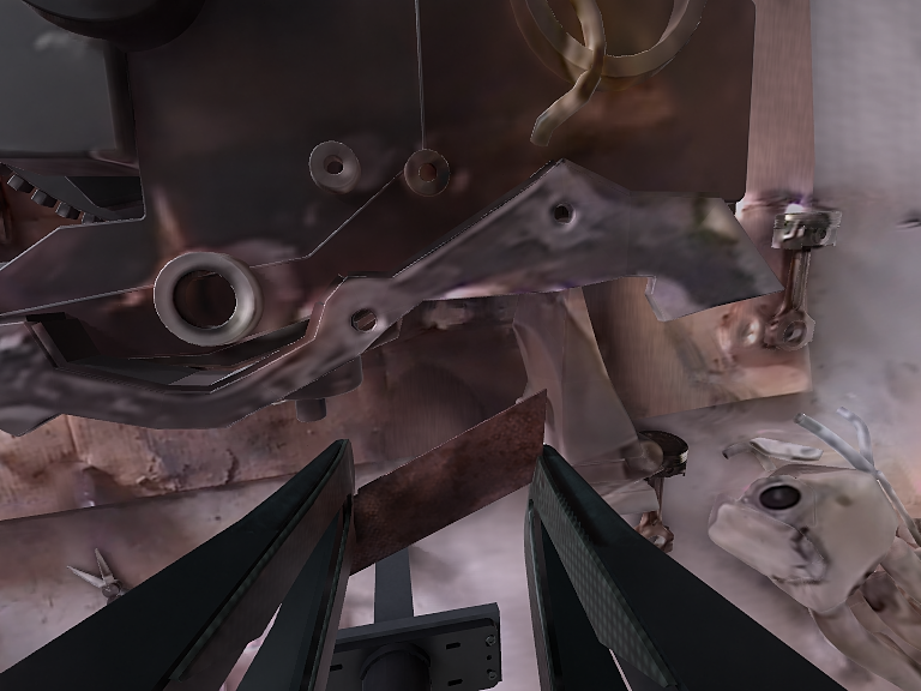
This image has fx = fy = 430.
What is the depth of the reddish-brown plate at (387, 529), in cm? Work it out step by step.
Actual size ≈ 4.8 cm
Edges: (355, 533), (544, 432)
Size in pixels = √((544 - 355)² + (533 - 432)²) = 214 px
Distance = focal length × actual size / size in pixels = 430 × 4.8 / 214 = 9.6 cm
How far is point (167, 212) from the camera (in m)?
0.12
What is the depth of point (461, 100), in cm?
12.6
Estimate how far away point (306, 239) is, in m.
0.13
